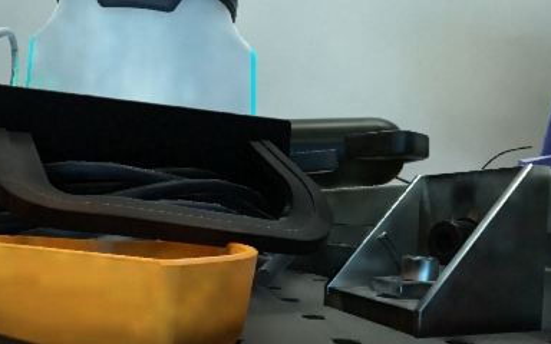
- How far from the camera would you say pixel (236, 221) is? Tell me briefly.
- Its depth is about 12.8 cm.
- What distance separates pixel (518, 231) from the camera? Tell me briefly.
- 11.9 cm from the camera.
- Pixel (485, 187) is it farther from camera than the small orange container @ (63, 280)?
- Yes.
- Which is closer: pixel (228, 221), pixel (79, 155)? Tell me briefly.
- That's pixel (228, 221).
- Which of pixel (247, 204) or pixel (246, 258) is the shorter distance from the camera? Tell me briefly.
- Pixel (246, 258), I think.
